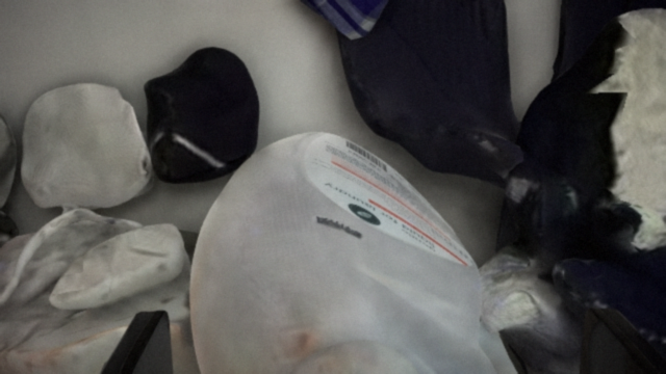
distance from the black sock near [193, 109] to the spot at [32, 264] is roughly 128 millimeters
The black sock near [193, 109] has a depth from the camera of 447 millimeters.
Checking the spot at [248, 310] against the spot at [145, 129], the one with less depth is the spot at [248, 310].
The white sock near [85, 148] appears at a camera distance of 461 millimeters.
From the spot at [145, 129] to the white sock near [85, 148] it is 46 millimeters.
